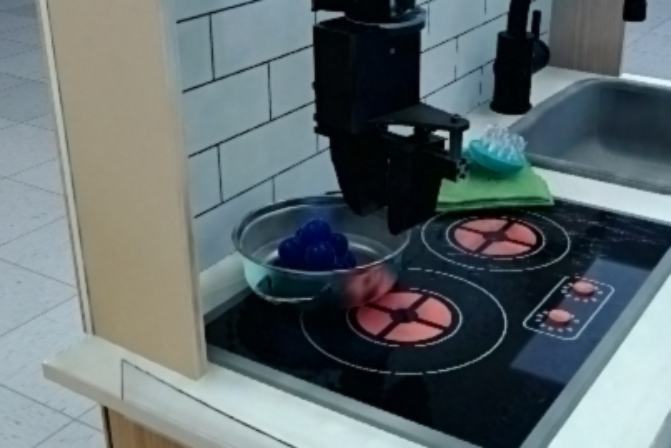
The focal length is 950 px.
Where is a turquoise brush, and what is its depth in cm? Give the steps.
Position in the image: (502, 154)
Endpoints: (471, 139), (519, 155)
Span in the image = √((519 − 471)² + (155 − 139)²) = 51 px
Real span ≈ 3.7 cm
Depth = focal length × real span / span in the image = 950 × 3.7 / 51 = 68.9 cm
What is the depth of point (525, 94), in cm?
81.3
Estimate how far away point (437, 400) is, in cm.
43.6
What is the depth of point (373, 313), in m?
0.505
